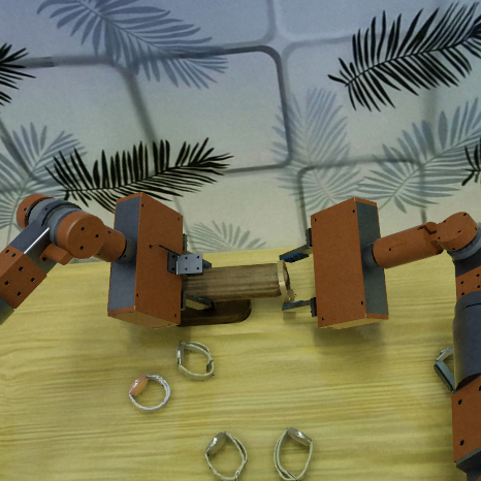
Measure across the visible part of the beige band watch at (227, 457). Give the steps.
Physical size ≈ 5.3 cm
Opposite edges: (210, 440), (241, 471)
Size in pixels = √((241 - 210)² + (471 - 440)²) = 44 px
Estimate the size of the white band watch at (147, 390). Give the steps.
Physical size ≈ 5.6 cm
Opposite edges: (135, 378), (164, 407)
Size in pixels = √((164 - 135)² + (407 - 378)²) = 41 px
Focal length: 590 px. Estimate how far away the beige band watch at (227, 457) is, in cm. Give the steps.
Depth = focal length × physical size / size in pixels = 590 × 5.3 / 44 = 71.1 cm
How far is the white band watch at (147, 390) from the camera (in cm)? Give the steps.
Depth = focal length × physical size / size in pixels = 590 × 5.6 / 41 = 80.6 cm
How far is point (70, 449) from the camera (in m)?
0.789
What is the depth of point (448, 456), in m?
0.737
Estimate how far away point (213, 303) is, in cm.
90.1
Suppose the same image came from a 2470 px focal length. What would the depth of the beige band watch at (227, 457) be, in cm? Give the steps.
Depth = focal length × physical size / size in pixels = 2470 × 5.3 / 44 = 297.5 cm
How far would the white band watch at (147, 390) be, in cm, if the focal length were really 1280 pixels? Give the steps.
Depth = focal length × physical size / size in pixels = 1280 × 5.6 / 41 = 174.8 cm
